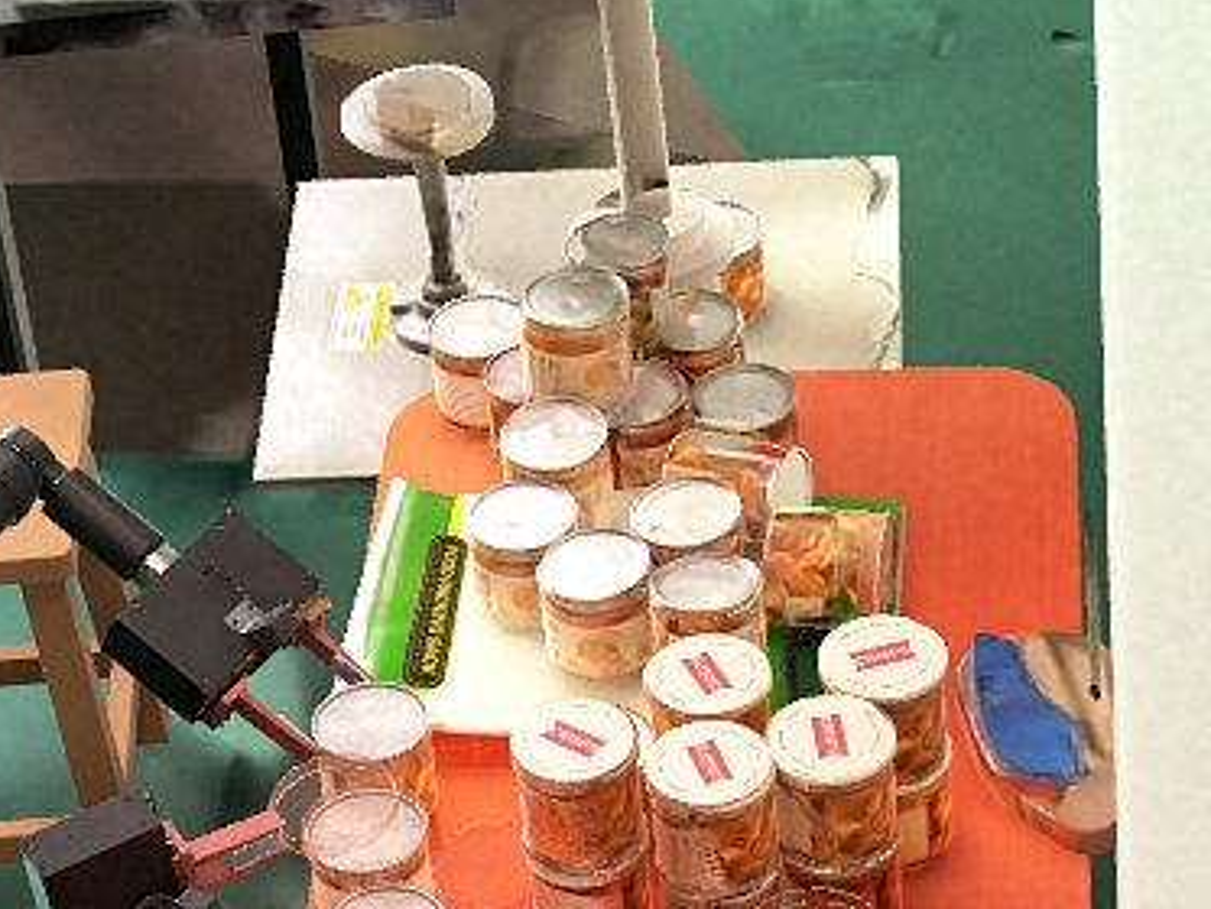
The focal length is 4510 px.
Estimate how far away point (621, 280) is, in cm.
346.0
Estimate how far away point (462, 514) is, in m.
3.479
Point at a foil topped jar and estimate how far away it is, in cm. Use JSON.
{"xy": [615, 641], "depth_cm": 327.4}
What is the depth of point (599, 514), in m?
3.423
